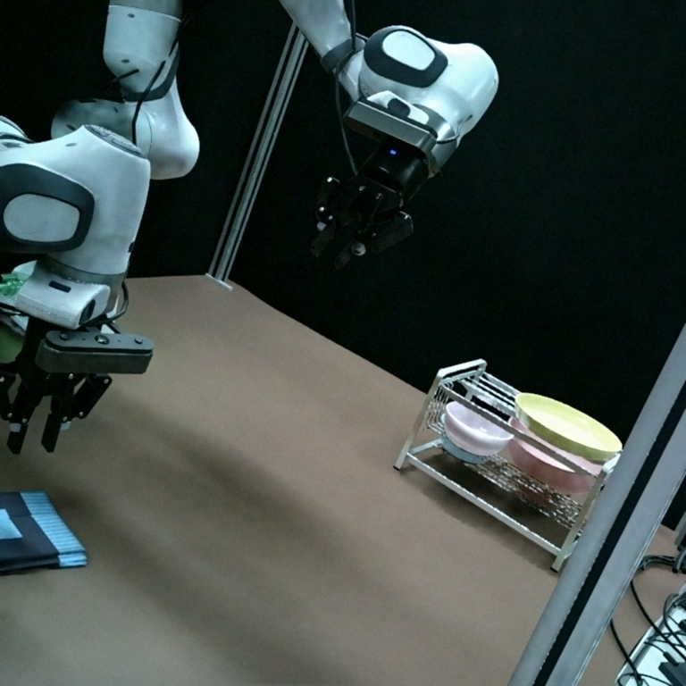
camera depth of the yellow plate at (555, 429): 1.59 m.
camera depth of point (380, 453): 1.69 m.
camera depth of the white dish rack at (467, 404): 1.57 m.
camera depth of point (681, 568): 1.69 m.
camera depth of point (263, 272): 2.23 m.
